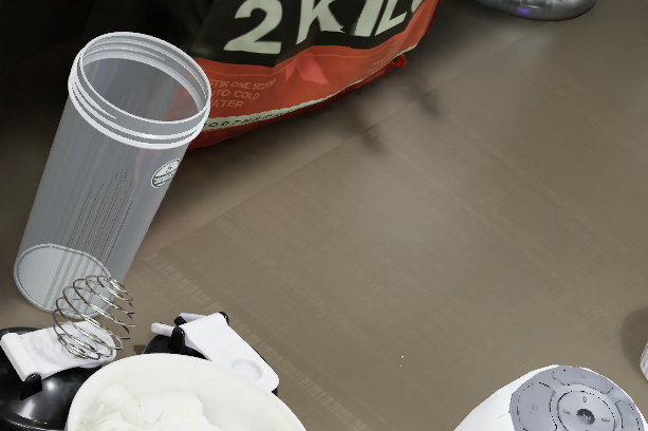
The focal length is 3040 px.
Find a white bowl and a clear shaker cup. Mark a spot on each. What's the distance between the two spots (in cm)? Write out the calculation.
White bowl: pixel (238, 404), depth: about 195.2 cm
Clear shaker cup: pixel (116, 128), depth: about 191.9 cm
Difference in the image plane: about 19.2 cm
Depth difference = 195.2 - 191.9 = 3.3 cm
Straight-line distance = sqrt(difference in the image plane^2 + depth difference^2) = sqrt(19.2^2 + 3.3^2) = 19.5 cm
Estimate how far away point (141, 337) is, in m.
2.045
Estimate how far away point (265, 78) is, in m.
2.171
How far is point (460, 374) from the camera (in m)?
2.131
